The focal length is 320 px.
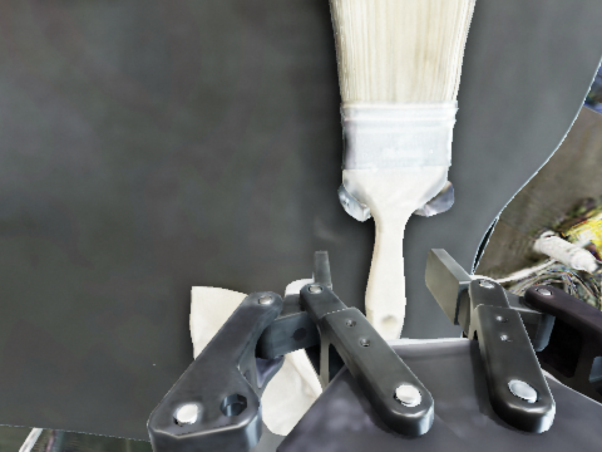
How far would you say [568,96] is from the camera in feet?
0.521

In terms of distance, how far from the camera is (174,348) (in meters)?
0.223

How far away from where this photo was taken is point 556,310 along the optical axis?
0.341 ft

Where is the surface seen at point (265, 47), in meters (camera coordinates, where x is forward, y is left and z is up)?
(0.161, 0.017, 0.089)

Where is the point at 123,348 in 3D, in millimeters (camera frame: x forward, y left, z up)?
(225, 119, -83)

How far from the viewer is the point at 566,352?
110 millimetres

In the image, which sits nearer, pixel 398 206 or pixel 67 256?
pixel 398 206

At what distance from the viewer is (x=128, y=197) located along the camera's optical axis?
0.190 m

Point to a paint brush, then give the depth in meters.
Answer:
(391, 124), 0.154 meters

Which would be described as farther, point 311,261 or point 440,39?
point 311,261

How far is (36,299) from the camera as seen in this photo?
215 millimetres

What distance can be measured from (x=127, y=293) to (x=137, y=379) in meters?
0.069

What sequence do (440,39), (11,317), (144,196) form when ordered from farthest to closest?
1. (11,317)
2. (144,196)
3. (440,39)

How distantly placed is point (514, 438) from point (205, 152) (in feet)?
0.566

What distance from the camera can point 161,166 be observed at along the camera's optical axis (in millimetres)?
183

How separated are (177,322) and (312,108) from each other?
0.523ft

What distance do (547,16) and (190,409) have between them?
0.217m

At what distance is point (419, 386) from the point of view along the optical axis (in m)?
0.071
